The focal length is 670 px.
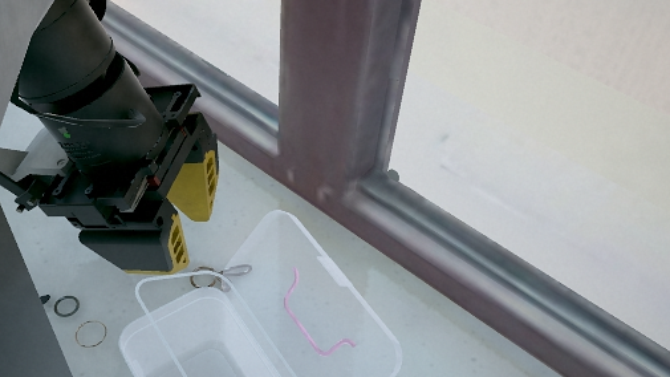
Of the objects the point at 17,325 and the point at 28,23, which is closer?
the point at 17,325

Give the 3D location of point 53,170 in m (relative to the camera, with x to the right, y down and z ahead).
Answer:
(-0.168, -0.011, 0.399)

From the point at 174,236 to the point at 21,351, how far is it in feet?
0.857

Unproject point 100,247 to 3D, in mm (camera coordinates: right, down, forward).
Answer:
(-145, 36, 412)

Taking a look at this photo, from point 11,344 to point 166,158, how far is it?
0.249 metres

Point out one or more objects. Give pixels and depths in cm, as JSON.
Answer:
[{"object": "clear plastic box", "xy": [258, 349], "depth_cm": 39.8}]

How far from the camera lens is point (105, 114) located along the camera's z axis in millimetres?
360

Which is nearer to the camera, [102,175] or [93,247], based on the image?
[102,175]

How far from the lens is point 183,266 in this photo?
444 mm

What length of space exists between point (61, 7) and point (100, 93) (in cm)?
4.9

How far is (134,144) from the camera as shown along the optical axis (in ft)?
1.242

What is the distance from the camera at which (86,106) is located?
0.353 metres

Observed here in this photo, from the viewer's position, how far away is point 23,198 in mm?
431

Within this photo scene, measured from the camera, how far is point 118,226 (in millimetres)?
397

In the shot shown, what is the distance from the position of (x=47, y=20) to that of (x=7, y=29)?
110 mm

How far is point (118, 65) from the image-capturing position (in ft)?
1.222

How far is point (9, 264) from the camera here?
15.3cm

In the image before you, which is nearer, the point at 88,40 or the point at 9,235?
the point at 9,235
